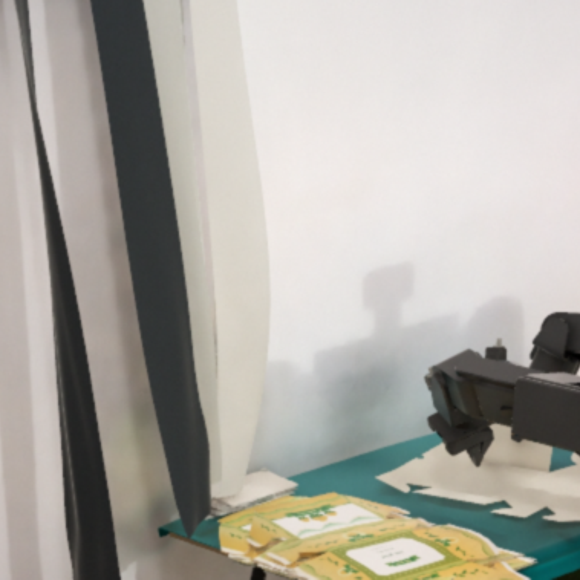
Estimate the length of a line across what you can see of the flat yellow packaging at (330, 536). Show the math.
Physical size ≈ 32.3 cm
Opposite edges: (248, 536), (483, 536)
Size in the image = 483 - 248 = 235 px
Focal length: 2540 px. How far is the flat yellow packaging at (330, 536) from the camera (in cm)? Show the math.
Distance from the camera = focal length · physical size / size in the image = 2540 · 32.3 / 235 = 349.1 cm
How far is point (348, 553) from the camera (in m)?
3.403
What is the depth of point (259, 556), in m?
3.444
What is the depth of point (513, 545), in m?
3.508
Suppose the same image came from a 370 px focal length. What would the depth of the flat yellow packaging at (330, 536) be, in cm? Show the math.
Distance from the camera = focal length · physical size / size in the image = 370 · 32.3 / 235 = 50.9 cm
